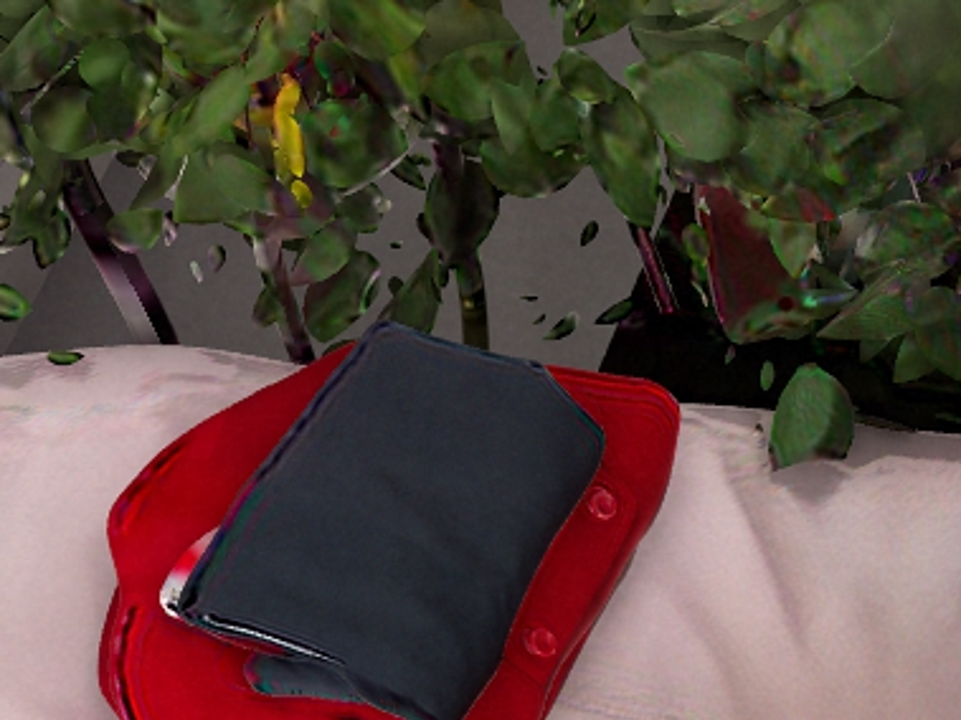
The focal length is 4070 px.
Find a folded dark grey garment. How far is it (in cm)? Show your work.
Position in the image: (366, 513)
Edge pixels: (284, 433), (514, 621)
Size in the image = √((514 - 284)² + (621 - 433)²) = 297 px
Actual size ≈ 21.1 cm
Distance = focal length × actual size / size in the image = 4070 × 21.1 / 297 = 289.1 cm
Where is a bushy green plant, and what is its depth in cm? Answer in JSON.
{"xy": [797, 100], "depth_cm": 278.2}
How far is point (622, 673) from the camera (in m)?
2.828
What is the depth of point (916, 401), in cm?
303.4
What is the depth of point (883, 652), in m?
2.833
